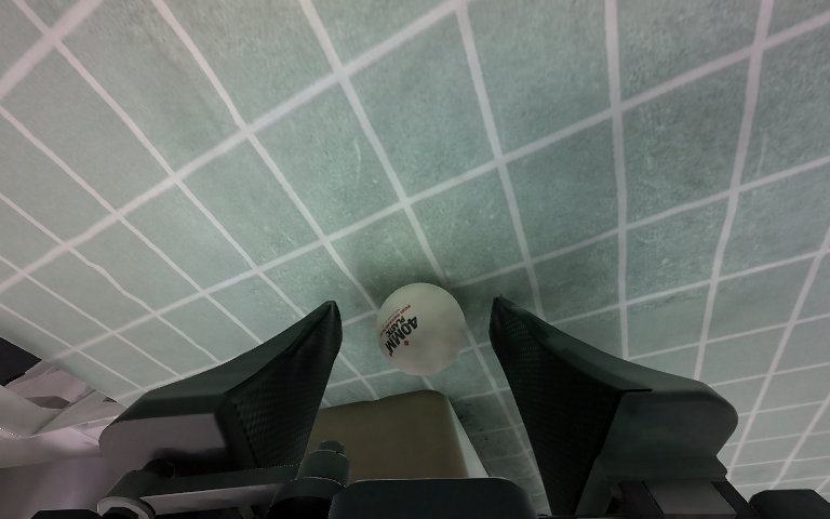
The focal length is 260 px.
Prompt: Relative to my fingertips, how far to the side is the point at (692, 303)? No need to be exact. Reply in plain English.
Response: For the fingers to line up with the point at (692, 303), the hand should shift 6 inches right.

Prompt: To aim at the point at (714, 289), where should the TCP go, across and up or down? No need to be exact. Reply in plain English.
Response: Aligning the claw with the point at (714, 289) in the gripper's frame takes 6 inches right and 0 inches up.

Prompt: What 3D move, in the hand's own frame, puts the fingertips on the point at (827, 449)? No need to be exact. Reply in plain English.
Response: Using the gripper's own axes, the move from the fingertips to the point at (827, 449) is 13 inches right, 6 inches down and 1 inch forward.

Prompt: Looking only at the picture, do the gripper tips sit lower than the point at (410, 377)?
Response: No.

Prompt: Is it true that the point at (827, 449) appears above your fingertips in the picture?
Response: No.

